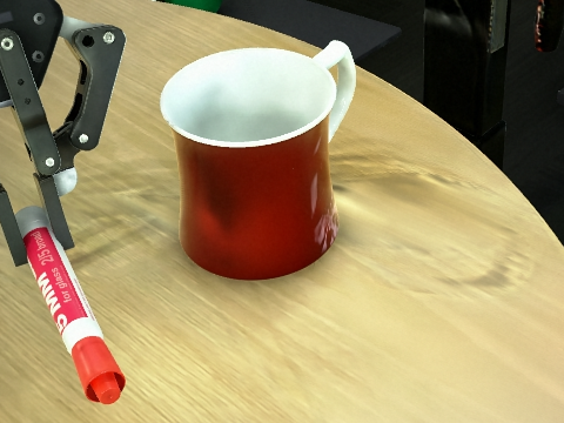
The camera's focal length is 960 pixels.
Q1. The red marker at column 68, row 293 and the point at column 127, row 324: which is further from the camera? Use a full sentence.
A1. Seen from the camera, of the red marker at column 68, row 293 and the point at column 127, row 324 the further one is the point at column 127, row 324.

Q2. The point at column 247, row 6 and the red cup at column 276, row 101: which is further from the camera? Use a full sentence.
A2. Seen from the camera, of the point at column 247, row 6 and the red cup at column 276, row 101 the further one is the point at column 247, row 6.

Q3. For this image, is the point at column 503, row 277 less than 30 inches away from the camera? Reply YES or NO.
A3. YES.

